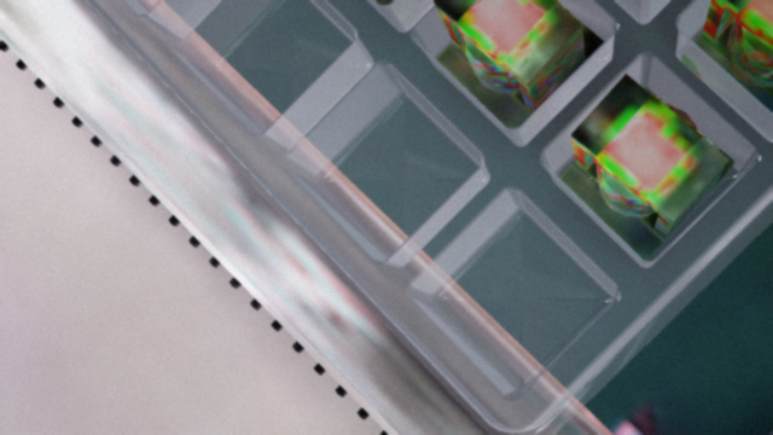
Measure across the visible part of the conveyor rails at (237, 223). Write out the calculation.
Real size ≈ 2.3 cm
Edge pixels: (209, 251), (264, 198)
Size in pixels = √((264 − 209)² + (251 − 198)²) = 76 px
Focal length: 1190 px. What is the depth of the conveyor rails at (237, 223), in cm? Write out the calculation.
Distance from the camera = focal length × real size ÷ size in pixels = 1190 × 2.3 ÷ 76 = 36.0 cm
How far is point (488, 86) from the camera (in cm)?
32.4
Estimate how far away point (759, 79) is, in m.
0.306
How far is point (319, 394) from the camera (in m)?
0.422
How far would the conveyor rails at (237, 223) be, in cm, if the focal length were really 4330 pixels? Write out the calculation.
Distance from the camera = focal length × real size ÷ size in pixels = 4330 × 2.3 ÷ 76 = 131.0 cm
